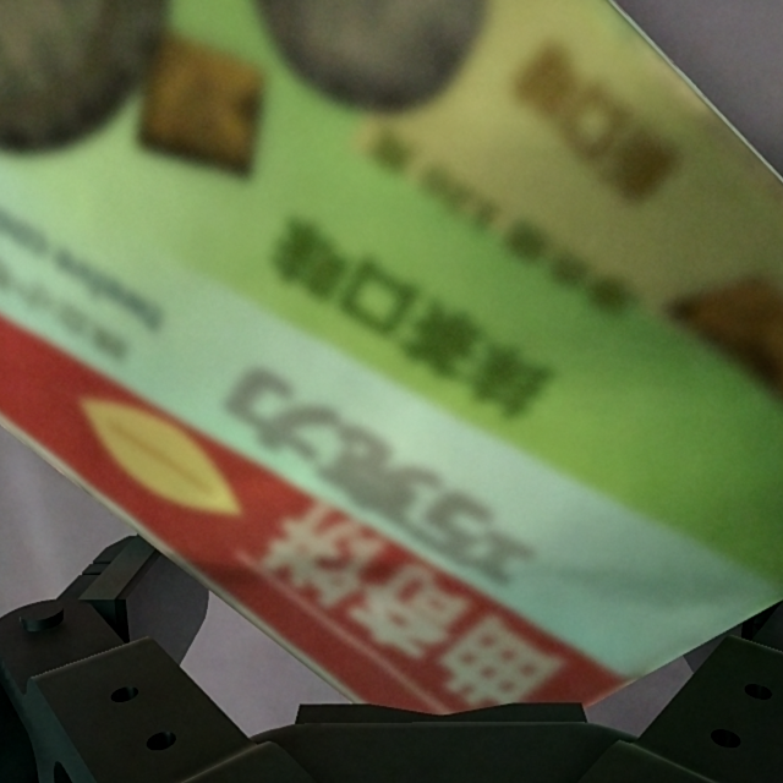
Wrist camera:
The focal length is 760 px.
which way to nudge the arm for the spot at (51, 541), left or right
Left.

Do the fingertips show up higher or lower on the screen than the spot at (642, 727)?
Higher.

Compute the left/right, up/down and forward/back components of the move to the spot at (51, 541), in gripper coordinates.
96 millimeters left, 17 millimeters down, 42 millimeters forward.

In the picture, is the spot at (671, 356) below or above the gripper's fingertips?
Above.

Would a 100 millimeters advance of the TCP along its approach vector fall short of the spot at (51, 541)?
No.

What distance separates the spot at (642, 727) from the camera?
181 millimeters.

